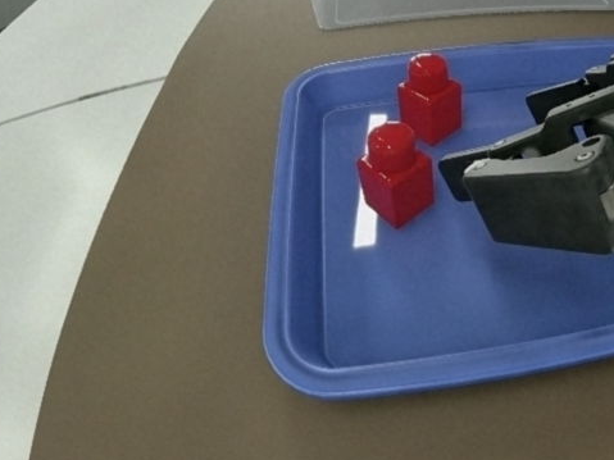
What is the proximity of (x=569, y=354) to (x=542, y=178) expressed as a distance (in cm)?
10.7

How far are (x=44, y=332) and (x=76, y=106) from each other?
30.4 centimetres

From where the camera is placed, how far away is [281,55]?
46.0cm

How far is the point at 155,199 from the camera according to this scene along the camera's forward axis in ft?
1.193

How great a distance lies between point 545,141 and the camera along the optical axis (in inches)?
5.95

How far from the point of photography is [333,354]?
0.246 metres

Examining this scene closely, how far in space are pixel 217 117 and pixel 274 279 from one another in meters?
0.215

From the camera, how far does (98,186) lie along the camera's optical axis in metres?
0.400

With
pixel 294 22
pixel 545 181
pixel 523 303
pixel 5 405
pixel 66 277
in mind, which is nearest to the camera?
pixel 545 181

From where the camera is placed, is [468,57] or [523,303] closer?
[523,303]

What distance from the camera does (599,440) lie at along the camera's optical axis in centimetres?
18.2

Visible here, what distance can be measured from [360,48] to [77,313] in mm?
335

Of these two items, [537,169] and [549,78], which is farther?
[549,78]

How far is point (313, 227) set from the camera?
0.293 m

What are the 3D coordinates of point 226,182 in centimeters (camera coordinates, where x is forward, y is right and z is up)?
(35.5, -6.0, 3.4)

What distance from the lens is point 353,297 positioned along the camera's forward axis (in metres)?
0.265

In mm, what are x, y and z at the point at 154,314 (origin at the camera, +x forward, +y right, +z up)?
(294, -96, -52)

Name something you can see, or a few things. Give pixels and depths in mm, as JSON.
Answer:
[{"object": "red block", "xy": [424, 113], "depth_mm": 306}]
